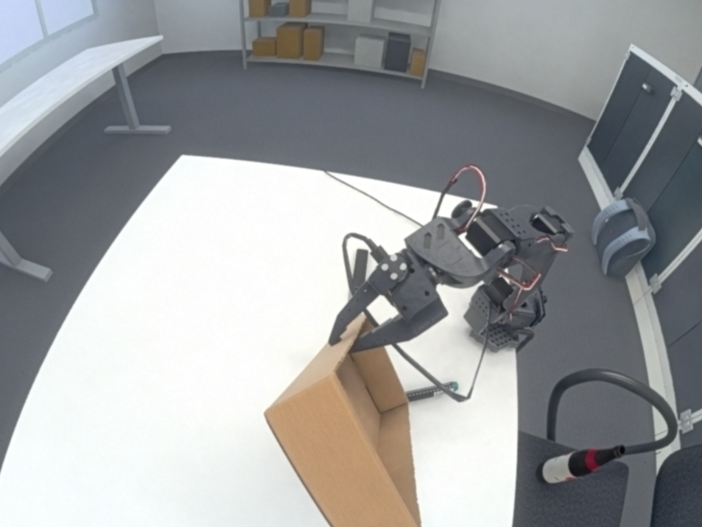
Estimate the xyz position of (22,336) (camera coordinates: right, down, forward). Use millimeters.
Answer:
(-1625, 350, 1128)

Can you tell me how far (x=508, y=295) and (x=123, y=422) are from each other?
58.2 centimetres

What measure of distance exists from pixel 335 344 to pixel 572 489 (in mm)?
774

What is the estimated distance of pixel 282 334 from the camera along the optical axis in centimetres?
51.5

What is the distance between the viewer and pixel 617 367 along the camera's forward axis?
1.299m

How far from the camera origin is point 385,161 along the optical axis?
209.9cm

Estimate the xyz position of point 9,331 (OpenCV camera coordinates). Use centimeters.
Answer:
(-175.7, 33.6, 112.6)

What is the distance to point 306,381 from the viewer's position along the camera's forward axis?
182 mm

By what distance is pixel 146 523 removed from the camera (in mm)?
310

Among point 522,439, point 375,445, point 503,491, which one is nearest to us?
point 375,445

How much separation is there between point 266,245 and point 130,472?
1.478 ft

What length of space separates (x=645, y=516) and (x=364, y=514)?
175.8cm

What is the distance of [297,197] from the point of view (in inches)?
28.10

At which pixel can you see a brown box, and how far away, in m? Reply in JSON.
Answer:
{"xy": [356, 486], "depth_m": 0.153}

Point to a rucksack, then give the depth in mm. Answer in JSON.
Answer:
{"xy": [628, 237], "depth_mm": 1388}

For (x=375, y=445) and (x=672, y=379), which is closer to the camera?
(x=375, y=445)

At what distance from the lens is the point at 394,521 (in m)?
0.150

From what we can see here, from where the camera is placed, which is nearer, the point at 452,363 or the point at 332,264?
the point at 452,363

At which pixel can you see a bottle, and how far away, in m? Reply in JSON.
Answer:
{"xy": [571, 461], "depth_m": 0.501}

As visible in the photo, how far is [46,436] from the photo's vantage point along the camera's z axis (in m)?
0.347
